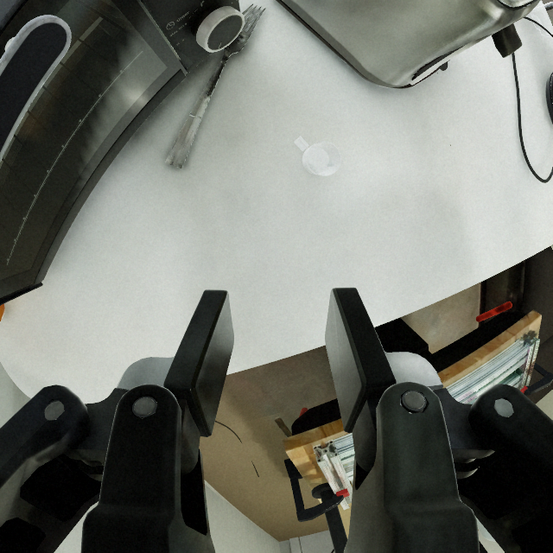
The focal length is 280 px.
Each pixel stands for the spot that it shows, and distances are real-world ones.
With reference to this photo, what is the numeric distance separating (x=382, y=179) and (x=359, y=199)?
0.036 m

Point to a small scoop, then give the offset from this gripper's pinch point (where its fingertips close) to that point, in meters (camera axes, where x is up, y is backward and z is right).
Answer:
[321,157], offset (0.134, -0.184, 0.046)

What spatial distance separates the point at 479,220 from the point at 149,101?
42.1 cm

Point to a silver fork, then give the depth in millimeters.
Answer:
[201, 104], 238 millimeters

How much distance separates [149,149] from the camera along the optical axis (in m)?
0.250

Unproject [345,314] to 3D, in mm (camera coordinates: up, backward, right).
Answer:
(-9, -68, 17)

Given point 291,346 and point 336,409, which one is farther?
point 336,409

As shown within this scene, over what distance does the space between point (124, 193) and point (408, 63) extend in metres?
0.305

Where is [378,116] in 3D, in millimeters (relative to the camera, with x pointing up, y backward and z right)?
(176, -262, 112)

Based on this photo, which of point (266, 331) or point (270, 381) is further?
point (270, 381)

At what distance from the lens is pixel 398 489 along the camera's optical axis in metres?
0.028

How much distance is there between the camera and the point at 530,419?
3.2cm

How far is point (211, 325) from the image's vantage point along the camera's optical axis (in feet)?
0.213

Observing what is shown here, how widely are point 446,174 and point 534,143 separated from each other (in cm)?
22.6

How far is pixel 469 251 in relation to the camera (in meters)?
0.331

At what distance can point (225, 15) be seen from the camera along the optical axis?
0.142 m

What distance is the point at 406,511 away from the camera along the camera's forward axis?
0.077 ft

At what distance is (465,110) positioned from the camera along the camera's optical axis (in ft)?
0.866

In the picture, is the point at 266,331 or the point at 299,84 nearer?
the point at 299,84
